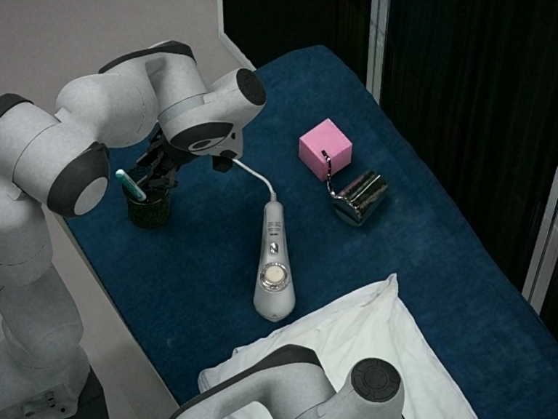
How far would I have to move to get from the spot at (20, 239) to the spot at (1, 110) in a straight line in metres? 0.19
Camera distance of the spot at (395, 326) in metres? 3.22
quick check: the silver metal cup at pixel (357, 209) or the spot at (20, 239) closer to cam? spot at (20, 239)
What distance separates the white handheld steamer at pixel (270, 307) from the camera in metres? 3.19
